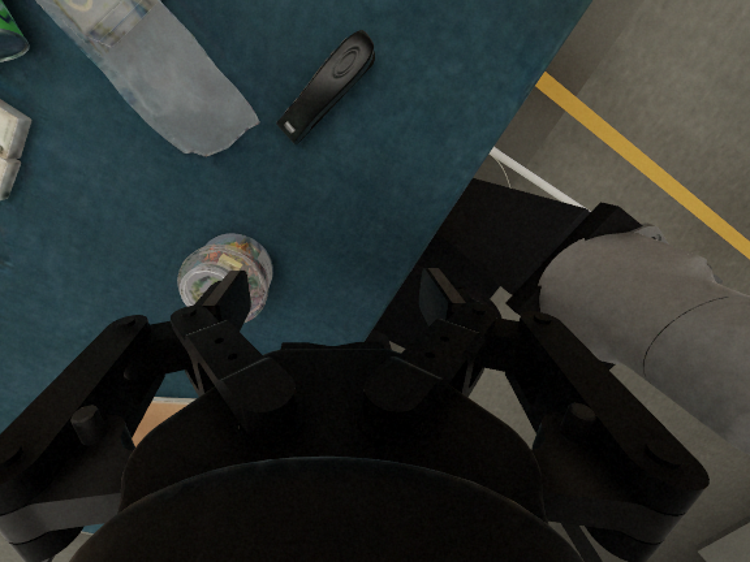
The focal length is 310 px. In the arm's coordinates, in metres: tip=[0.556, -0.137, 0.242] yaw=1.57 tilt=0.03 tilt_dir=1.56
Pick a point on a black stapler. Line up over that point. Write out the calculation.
Black stapler: pixel (294, 125)
Where the gripper would land: (329, 198)
Error right in the picture: about -0.033 m
Error up in the picture: about 0.079 m
Picture right, in the arm's axes = (cos(yaw), sin(yaw)) = (cos(1.57), sin(1.57)) = (0.001, 1.000)
Picture up, in the arm's axes = (-sin(yaw), cos(yaw)) = (-1.000, 0.001)
Move = error right * picture right + error up * picture up = -0.033 * (0.001, 1.000) + 0.079 * (-1.000, 0.001) = (-0.079, -0.033) m
Goal = tip + move = (0.556, -0.137) + (-0.079, -0.033) = (0.477, -0.170) m
Length of the move = sqrt((-0.079)^2 + (-0.033)^2) = 0.086 m
Lined up already (within 0.02 m)? 0.086 >= 0.02, so no
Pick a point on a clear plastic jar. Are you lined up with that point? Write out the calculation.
Clear plastic jar: pixel (268, 267)
Where the gripper would land: (329, 198)
Error right in the picture: about -0.079 m
Error up in the picture: about -0.081 m
Picture right, in the arm's axes = (cos(yaw), sin(yaw)) = (cos(1.57), sin(1.57)) = (0.001, 1.000)
Picture up, in the arm's axes = (-sin(yaw), cos(yaw)) = (-1.000, 0.001)
Move = error right * picture right + error up * picture up = -0.079 * (0.001, 1.000) + (-0.081) * (-1.000, 0.001) = (0.081, -0.079) m
Goal = tip + move = (0.556, -0.137) + (0.081, -0.079) = (0.637, -0.216) m
Length of the move = sqrt(0.081^2 + (-0.079)^2) = 0.113 m
Lined up (within 0.02 m)? 0.113 >= 0.02, so no
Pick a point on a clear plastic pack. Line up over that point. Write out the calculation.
Clear plastic pack: pixel (166, 59)
Where the gripper would land: (329, 198)
Error right in the picture: about -0.153 m
Error up in the picture: about 0.138 m
Picture right, in the arm's axes = (cos(yaw), sin(yaw)) = (cos(1.57), sin(1.57)) = (0.001, 1.000)
Picture up, in the arm's axes = (-sin(yaw), cos(yaw)) = (-1.000, 0.001)
Move = error right * picture right + error up * picture up = -0.153 * (0.001, 1.000) + 0.138 * (-1.000, 0.001) = (-0.138, -0.153) m
Goal = tip + move = (0.556, -0.137) + (-0.138, -0.153) = (0.418, -0.290) m
Length of the move = sqrt((-0.138)^2 + (-0.153)^2) = 0.206 m
Lined up already (within 0.02 m)? 0.206 >= 0.02, so no
